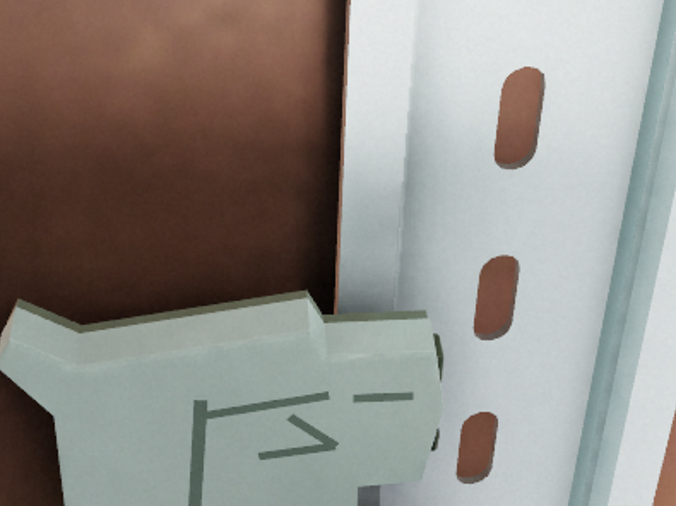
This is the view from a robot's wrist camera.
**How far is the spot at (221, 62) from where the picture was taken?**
0.113 metres

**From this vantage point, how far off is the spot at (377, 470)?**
0.116 metres

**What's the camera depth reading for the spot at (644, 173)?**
0.127 metres

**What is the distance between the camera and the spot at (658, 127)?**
0.123 metres

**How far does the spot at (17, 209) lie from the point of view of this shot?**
0.116 metres

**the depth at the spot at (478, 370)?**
0.139 metres

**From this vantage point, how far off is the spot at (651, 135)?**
0.124 metres

